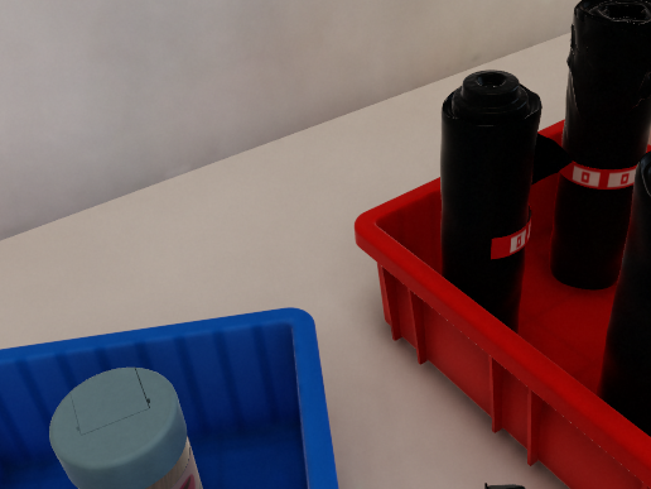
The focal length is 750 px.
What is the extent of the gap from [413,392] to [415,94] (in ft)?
1.12

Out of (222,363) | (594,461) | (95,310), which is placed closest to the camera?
(594,461)

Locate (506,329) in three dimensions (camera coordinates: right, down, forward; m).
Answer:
(0.078, 0.036, 0.317)

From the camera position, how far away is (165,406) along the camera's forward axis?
0.939ft

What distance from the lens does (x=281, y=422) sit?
0.37 meters

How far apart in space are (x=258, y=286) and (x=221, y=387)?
0.403 ft

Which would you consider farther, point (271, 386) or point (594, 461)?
point (271, 386)

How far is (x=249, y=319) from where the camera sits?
33.8cm

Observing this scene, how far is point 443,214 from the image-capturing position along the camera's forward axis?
34.6cm

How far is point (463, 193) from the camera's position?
0.33m

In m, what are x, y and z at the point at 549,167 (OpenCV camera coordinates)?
(0.100, -0.034, 0.330)

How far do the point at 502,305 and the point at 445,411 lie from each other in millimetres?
63

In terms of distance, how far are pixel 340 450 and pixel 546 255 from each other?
7.33 inches

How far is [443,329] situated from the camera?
369 millimetres

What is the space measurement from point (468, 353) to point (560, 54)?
430 mm

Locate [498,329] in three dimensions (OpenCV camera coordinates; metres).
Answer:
(0.075, 0.036, 0.318)

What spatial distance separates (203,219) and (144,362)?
206 millimetres

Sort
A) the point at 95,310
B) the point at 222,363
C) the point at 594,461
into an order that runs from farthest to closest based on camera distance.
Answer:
the point at 95,310, the point at 222,363, the point at 594,461

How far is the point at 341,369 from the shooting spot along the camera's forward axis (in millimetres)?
406

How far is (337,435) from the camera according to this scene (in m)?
0.37

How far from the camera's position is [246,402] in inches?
14.22
